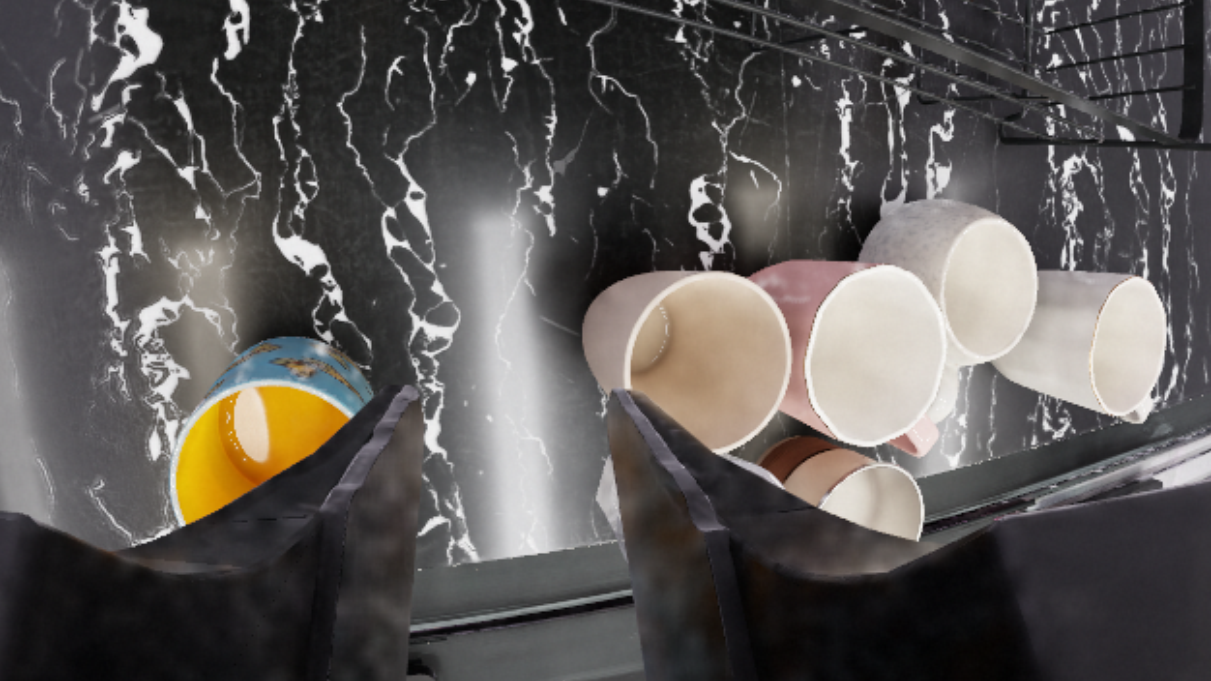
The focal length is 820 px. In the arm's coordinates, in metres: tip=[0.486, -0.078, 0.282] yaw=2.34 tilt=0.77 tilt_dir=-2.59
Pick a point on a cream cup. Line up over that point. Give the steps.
Cream cup: at (1074, 329)
Going straight down, the gripper lands at: (403, 271)
Error right in the picture ≈ 0.361 m
Error up in the picture ≈ -0.039 m
Picture right, in the arm's axes = (cos(yaw), sin(yaw)) = (cos(2.34), sin(2.34)) = (-0.696, 0.718)
Picture up, in the arm's axes = (-sin(yaw), cos(yaw)) = (-0.718, -0.696)
Move = error right · picture right + error up · picture up = 0.361 · (-0.696, 0.718) + (-0.039) · (-0.718, -0.696) = (-0.223, 0.286) m
Target = tip + move = (0.486, -0.078) + (-0.223, 0.286) = (0.263, 0.208) m
Distance to move = √((-0.223)² + 0.286²) = 0.363 m
Already lined up (within 0.02 m)? 0.363 ≥ 0.02, so no
